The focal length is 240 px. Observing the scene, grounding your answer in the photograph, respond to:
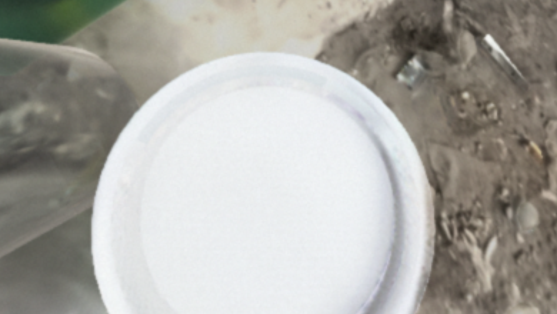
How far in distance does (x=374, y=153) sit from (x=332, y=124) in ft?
0.118

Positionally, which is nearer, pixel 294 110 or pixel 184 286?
pixel 184 286

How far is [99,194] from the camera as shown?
14.3 cm

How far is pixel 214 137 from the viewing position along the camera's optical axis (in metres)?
0.162

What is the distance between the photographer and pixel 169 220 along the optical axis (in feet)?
0.497

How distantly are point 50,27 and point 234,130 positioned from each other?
0.266 m

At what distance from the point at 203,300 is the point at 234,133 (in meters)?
0.102

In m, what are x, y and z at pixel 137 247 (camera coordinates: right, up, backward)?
(-0.086, -0.054, -0.151)

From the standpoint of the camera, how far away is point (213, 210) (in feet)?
0.510

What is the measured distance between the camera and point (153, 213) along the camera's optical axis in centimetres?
15.1

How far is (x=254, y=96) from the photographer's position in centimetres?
17.0

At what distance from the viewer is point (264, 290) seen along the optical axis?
152 mm

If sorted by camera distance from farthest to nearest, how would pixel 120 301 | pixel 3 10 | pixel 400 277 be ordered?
1. pixel 3 10
2. pixel 400 277
3. pixel 120 301

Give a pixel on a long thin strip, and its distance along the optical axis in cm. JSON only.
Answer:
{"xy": [502, 59], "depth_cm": 45.6}

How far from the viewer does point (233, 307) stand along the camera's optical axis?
149mm

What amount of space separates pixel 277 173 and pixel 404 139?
0.092m

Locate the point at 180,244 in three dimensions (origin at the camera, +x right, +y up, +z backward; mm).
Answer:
(-59, -52, -150)

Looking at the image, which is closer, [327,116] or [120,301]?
[120,301]
